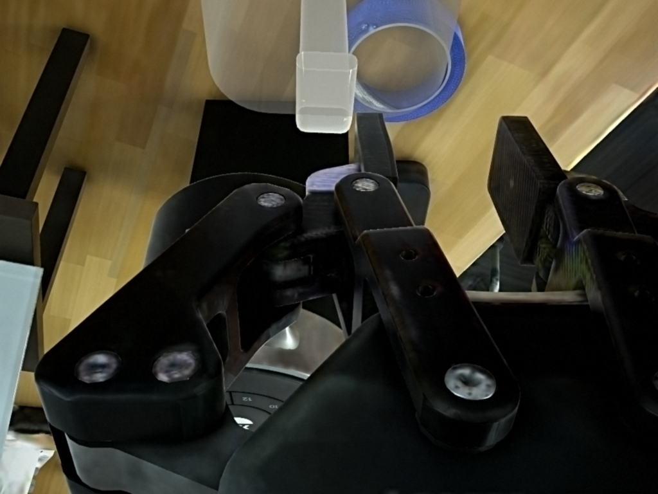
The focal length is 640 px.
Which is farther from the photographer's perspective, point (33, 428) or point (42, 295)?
point (33, 428)

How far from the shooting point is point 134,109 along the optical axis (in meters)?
0.56

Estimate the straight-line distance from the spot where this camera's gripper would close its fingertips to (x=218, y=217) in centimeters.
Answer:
7.7

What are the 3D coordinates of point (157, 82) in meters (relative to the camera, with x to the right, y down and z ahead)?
(-0.142, -0.137, 0.534)

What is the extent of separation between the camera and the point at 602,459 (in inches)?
3.00

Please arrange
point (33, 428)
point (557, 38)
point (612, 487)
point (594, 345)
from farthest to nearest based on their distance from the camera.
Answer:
point (33, 428) → point (557, 38) → point (594, 345) → point (612, 487)

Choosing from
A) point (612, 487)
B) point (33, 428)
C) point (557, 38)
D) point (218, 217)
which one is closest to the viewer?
point (612, 487)

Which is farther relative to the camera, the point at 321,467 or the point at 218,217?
the point at 218,217

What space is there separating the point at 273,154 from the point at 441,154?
0.17 m

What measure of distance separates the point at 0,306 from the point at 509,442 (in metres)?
0.38

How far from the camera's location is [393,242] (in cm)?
10.1

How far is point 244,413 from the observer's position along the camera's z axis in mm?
307

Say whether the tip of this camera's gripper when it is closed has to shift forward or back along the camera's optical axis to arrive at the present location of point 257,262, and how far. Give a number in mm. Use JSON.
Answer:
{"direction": "back", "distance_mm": 45}

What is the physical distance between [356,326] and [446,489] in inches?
1.75

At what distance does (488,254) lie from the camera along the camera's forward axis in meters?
1.92

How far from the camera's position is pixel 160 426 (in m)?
0.08

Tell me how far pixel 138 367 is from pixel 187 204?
259mm

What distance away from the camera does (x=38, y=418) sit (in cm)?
102.2

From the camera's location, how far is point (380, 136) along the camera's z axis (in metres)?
0.15

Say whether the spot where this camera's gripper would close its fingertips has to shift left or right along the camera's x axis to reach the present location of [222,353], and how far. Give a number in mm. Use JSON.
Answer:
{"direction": "left", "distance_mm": 47}

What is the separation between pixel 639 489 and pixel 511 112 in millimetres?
520

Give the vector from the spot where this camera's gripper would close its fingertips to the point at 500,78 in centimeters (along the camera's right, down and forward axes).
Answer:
(11.2, -11.3, 35.9)

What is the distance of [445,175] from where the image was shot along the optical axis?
2.030 ft

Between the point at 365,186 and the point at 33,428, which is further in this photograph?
the point at 33,428

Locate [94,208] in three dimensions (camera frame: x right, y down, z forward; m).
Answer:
(-0.240, -0.040, 0.658)

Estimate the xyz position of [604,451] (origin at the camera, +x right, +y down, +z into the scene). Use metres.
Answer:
(0.033, 0.025, 0.077)
